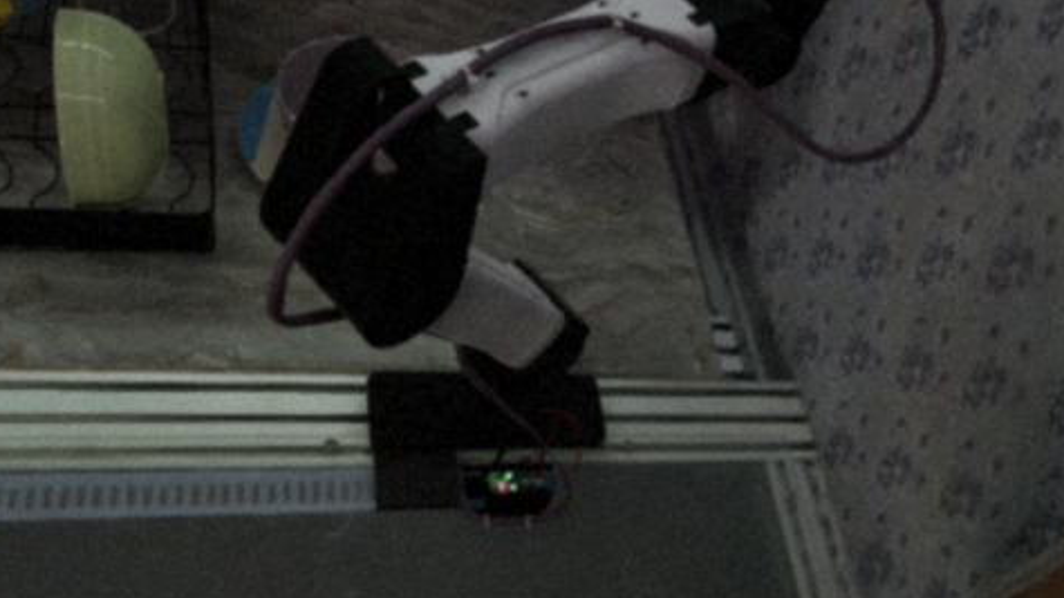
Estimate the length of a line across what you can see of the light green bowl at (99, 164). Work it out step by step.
Physical size ≈ 8.4 cm
Opposite edges: (56, 111), (167, 104)
Apparent size = √((167 − 56)² + (111 − 104)²) = 111 px
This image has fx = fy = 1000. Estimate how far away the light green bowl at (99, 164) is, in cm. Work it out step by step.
Distance from the camera = focal length × physical size / apparent size = 1000 × 8.4 / 111 = 75.7 cm
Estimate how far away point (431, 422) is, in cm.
82.4
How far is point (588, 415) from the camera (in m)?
0.871
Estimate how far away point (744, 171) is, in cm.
110.2
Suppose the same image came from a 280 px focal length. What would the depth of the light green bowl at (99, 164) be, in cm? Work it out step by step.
Distance from the camera = focal length × physical size / apparent size = 280 × 8.4 / 111 = 21.2 cm
